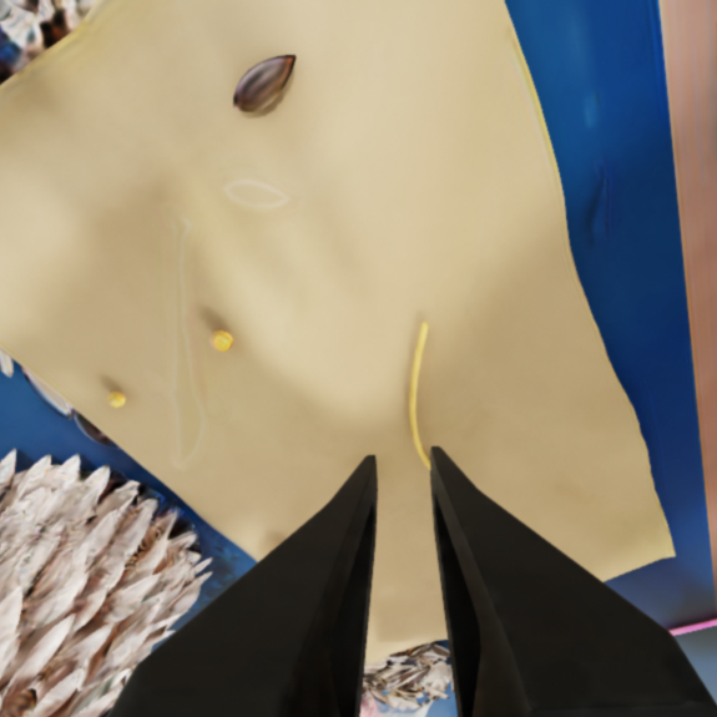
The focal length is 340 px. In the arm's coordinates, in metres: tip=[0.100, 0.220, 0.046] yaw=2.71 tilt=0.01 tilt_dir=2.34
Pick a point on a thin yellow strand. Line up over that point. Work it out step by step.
Thin yellow strand: at (424, 328)
Where the gripper would land: (402, 413)
Offset right in the picture ≈ 0.010 m
Offset up in the picture ≈ 0.039 m
Picture right, in the arm's axes = (cos(yaw), sin(yaw)) = (cos(2.71), sin(2.71)) = (-0.908, 0.418)
Picture up, in the arm's axes = (-sin(yaw), cos(yaw)) = (-0.418, -0.908)
Move = offset right * picture right + offset up * picture up = 0.010 * (-0.908, 0.418) + 0.039 * (-0.418, -0.908) = (-0.025, -0.031) m
Target = tip + move = (0.100, 0.220) + (-0.025, -0.031) = (0.075, 0.189) m
Distance to move = sqrt((-0.025)^2 + (-0.031)^2) = 0.040 m
Lined up already (within 0.02 m)? 0.040 >= 0.02, so no
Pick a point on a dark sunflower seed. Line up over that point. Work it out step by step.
Dark sunflower seed: at (263, 76)
Where the gripper would land: (402, 413)
Offset right in the picture ≈ -0.034 m
Offset up in the picture ≈ 0.112 m
Picture right, in the arm's axes = (cos(yaw), sin(yaw)) = (cos(2.71), sin(2.71)) = (-0.908, 0.418)
Picture up, in the arm's axes = (-sin(yaw), cos(yaw)) = (-0.418, -0.908)
Move = offset right * picture right + offset up * picture up = -0.034 * (-0.908, 0.418) + 0.112 * (-0.418, -0.908) = (-0.016, -0.116) m
Target = tip + move = (0.100, 0.220) + (-0.016, -0.116) = (0.084, 0.104) m
Distance to move = sqrt((-0.016)^2 + (-0.116)^2) = 0.117 m
Lined up already (within 0.02 m)? 0.117 >= 0.02, so no
